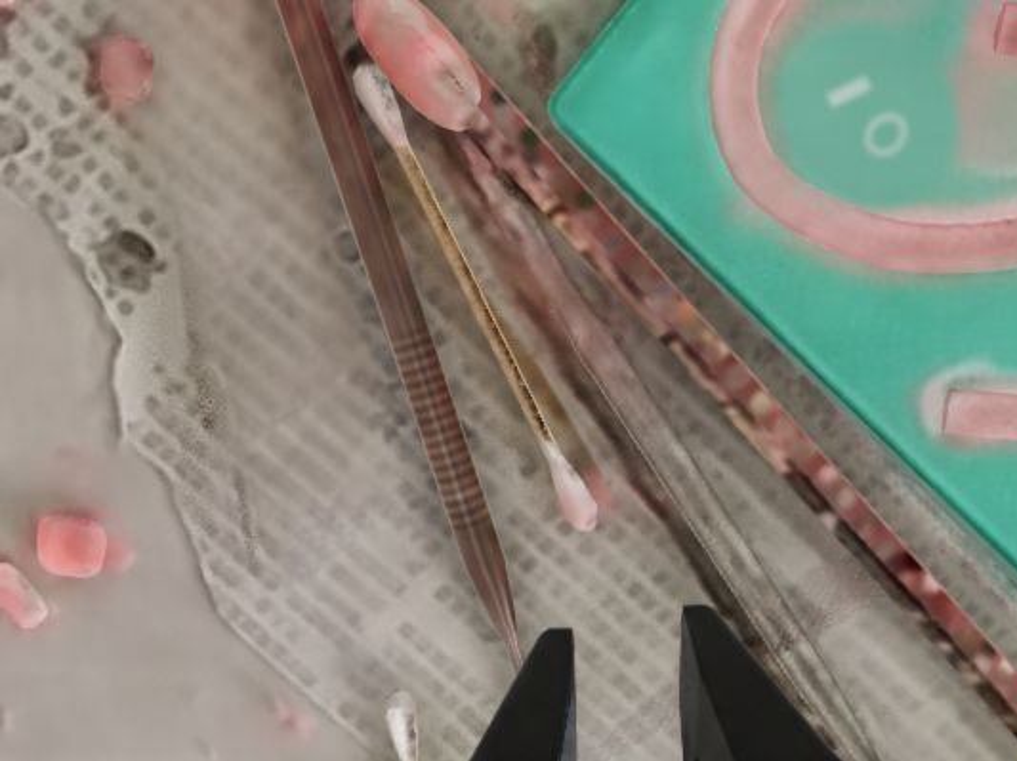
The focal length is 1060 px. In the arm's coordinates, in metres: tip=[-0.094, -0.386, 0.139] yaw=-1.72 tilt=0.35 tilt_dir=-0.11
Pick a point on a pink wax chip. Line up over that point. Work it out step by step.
Pink wax chip: pixel (86, 550)
Where the gripper would land: (618, 521)
Gap right in the image ≈ -0.081 m
Gap up in the image ≈ -0.002 m
Image right, in the arm's axes = (cos(yaw), sin(yaw)) = (cos(-1.72), sin(-1.72)) = (-0.149, -0.989)
Image up, in the arm's axes = (-sin(yaw), cos(yaw)) = (0.989, -0.149)
Move = gap right · image right + gap up · image up = -0.081 · (-0.149, -0.989) + (-0.002) · (0.989, -0.149) = (0.010, 0.080) m
Goal = tip + move = (-0.094, -0.386) + (0.010, 0.080) = (-0.084, -0.306) m
Length of the move = √(0.010² + 0.080²) = 0.081 m
Lined up already (within 0.02 m)? 0.081 ≥ 0.02, so no
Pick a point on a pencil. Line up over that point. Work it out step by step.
Pencil: pixel (722, 374)
Where the gripper would land: (618, 521)
Gap right in the image ≈ 0.015 m
Gap up in the image ≈ 0.023 m
Image right, in the arm's axes = (cos(yaw), sin(yaw)) = (cos(-1.72), sin(-1.72)) = (-0.149, -0.989)
Image up, in the arm's axes = (-sin(yaw), cos(yaw)) = (0.989, -0.149)
Move = gap right · image right + gap up · image up = 0.015 · (-0.149, -0.989) + 0.023 · (0.989, -0.149) = (0.021, -0.018) m
Goal = tip + move = (-0.094, -0.386) + (0.021, -0.018) = (-0.073, -0.404) m
Length of the move = √(0.021² + (-0.018)²) = 0.028 m
Lined up already (within 0.02 m)? 0.028 ≥ 0.02, so no
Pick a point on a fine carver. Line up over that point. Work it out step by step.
Fine carver: pixel (456, 470)
Where the gripper would land: (618, 521)
Gap right in the image ≈ -0.024 m
Gap up in the image ≈ 0.010 m
Image right, in the arm's axes = (cos(yaw), sin(yaw)) = (cos(-1.72), sin(-1.72)) = (-0.149, -0.989)
Image up, in the arm's axes = (-sin(yaw), cos(yaw)) = (0.989, -0.149)
Move = gap right · image right + gap up · image up = -0.024 · (-0.149, -0.989) + 0.010 · (0.989, -0.149) = (0.013, 0.022) m
Goal = tip + move = (-0.094, -0.386) + (0.013, 0.022) = (-0.081, -0.364) m
Length of the move = √(0.013² + 0.022²) = 0.026 m
Lined up already (within 0.02 m)? 0.026 ≥ 0.02, so no
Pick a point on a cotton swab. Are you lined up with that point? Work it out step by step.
Cotton swab: pixel (369, 84)
Where the gripper would land: (618, 521)
Gap right in the image ≈ -0.034 m
Gap up in the image ≈ 0.065 m
Image right, in the arm's axes = (cos(yaw), sin(yaw)) = (cos(-1.72), sin(-1.72)) = (-0.149, -0.989)
Image up, in the arm's axes = (-sin(yaw), cos(yaw)) = (0.989, -0.149)
Move = gap right · image right + gap up · image up = -0.034 · (-0.149, -0.989) + 0.065 · (0.989, -0.149) = (0.069, 0.024) m
Goal = tip + move = (-0.094, -0.386) + (0.069, 0.024) = (-0.025, -0.362) m
Length of the move = √(0.069² + 0.024²) = 0.073 m
Lined up (within 0.02 m)? 0.073 ≥ 0.02, so no
